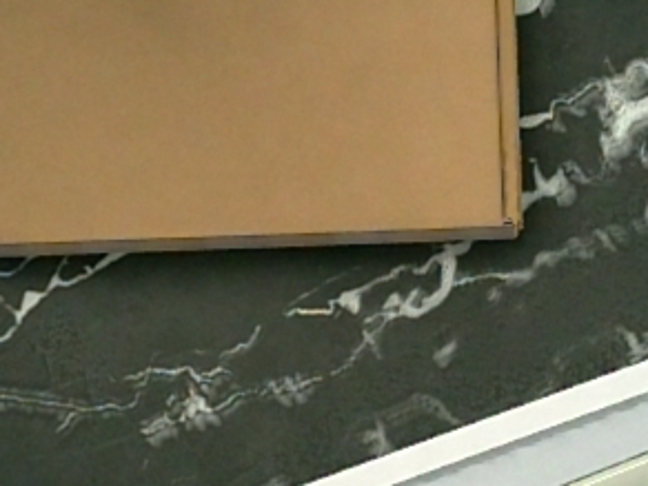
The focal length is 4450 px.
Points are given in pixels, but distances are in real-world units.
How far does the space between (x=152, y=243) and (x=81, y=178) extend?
0.04 meters

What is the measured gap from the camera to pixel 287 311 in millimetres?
1688

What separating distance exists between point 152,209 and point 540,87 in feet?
0.51

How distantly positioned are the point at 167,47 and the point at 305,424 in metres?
0.15

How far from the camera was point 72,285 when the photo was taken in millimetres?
1693

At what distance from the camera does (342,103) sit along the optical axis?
1660 millimetres

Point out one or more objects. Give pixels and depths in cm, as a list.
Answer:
- cardboard box (256, 54): 166.3 cm

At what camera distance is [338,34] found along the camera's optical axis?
1.66 m

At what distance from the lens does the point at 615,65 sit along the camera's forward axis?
169.0 cm

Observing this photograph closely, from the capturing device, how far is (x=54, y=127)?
1665mm

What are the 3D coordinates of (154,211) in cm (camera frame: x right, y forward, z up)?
(-6.3, 166.0, 1.2)

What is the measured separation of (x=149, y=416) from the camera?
1687 millimetres

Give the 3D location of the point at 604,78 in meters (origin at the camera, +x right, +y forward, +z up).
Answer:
(0.107, 1.689, 0.062)

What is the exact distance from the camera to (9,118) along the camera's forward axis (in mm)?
1666
